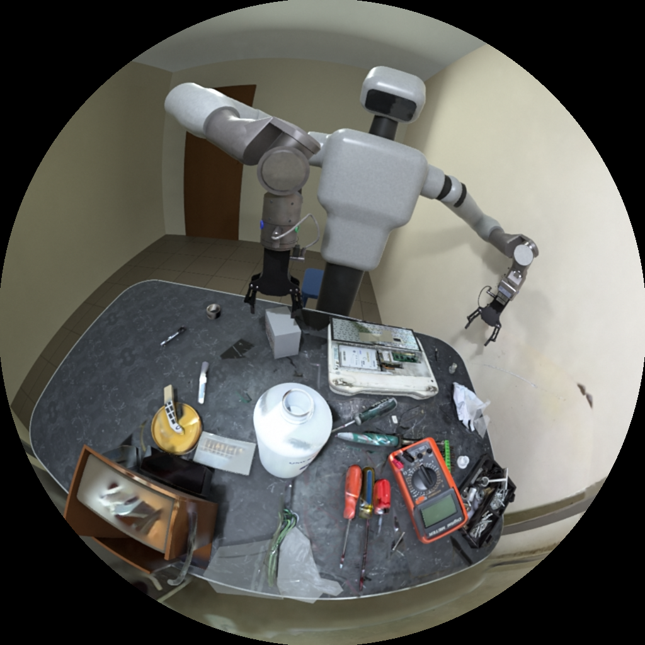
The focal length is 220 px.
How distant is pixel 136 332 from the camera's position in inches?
17.59

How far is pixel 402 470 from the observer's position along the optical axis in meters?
0.314

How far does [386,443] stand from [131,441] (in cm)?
48.6

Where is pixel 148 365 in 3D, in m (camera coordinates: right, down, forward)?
(-0.395, 0.097, 0.395)

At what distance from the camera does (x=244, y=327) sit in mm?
548

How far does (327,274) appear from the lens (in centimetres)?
69.8

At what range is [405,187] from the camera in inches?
17.47

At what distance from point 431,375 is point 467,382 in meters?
0.162

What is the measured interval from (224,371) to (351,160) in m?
0.552

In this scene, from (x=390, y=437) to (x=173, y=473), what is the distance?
1.258ft

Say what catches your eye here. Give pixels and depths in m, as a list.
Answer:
- orange screwdriver [356, 480]: 0.301 m
- clear plastic bag [295, 550]: 0.202 m
- grey cardboard box [280, 341]: 0.464 m
- white alcohol bottle [279, 422]: 0.200 m
- orange multimeter [426, 489]: 0.278 m
- brown box [188, 518]: 0.139 m

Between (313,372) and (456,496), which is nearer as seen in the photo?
(456,496)

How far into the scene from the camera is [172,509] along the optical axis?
12.2cm

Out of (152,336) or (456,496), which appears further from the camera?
(152,336)

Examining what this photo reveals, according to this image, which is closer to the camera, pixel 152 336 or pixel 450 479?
pixel 450 479

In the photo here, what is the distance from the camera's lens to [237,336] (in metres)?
0.522

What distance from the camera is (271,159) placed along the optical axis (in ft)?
0.707

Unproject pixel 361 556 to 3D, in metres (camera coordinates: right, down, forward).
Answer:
(0.064, 0.378, 0.214)
